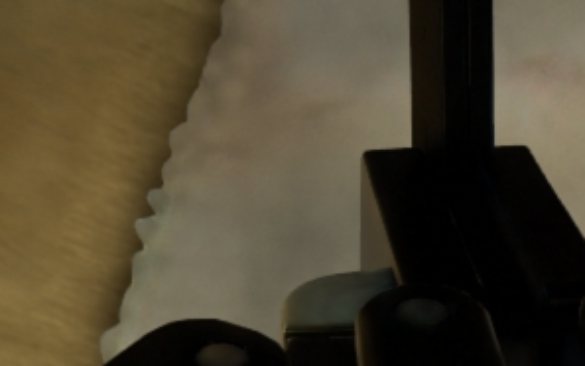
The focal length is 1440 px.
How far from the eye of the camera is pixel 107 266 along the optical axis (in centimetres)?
27.0

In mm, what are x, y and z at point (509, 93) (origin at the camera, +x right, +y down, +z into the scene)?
(39, -16, 264)

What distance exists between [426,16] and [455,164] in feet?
0.055

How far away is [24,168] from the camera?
0.262 meters

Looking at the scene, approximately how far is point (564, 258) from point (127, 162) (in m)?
0.135

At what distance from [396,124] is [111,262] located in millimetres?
59

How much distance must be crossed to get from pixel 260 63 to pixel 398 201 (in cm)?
10.6

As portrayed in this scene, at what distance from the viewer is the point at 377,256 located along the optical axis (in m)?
0.157

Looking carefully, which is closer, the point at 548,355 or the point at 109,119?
the point at 548,355

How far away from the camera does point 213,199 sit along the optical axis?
0.264 metres

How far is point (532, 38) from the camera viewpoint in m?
0.261

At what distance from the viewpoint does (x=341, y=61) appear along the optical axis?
0.258m

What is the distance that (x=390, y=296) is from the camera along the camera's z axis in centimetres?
12.9

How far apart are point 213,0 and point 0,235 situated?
59 millimetres

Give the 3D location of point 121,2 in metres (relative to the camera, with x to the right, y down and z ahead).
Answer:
(-0.030, -0.032, 0.253)

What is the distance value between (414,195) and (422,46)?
0.72 inches

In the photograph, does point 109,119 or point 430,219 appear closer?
point 430,219

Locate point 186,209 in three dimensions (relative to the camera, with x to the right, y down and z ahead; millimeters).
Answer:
(-20, 5, 264)

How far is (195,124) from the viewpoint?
0.258 meters

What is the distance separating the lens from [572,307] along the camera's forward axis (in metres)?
0.136
